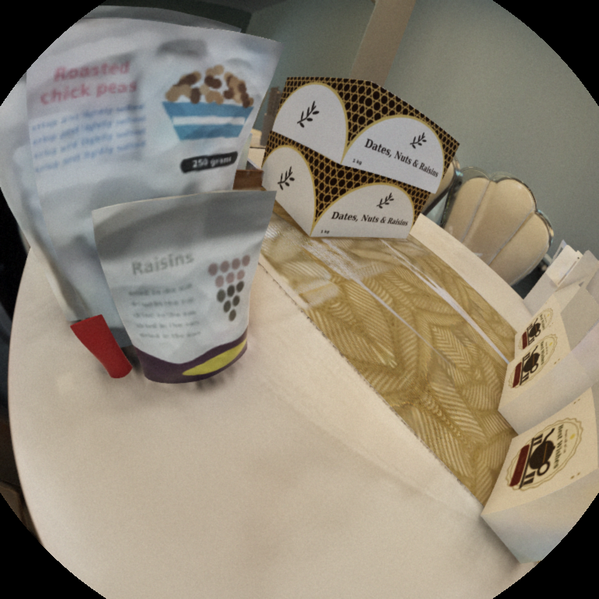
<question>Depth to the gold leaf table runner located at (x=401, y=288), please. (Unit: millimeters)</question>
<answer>290 mm.</answer>
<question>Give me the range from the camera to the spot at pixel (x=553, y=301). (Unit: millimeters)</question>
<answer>228 mm.</answer>
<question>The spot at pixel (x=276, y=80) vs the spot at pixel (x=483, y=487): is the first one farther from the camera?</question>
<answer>Yes.</answer>
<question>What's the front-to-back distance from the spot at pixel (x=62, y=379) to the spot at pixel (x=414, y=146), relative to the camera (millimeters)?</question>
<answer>151 mm.</answer>
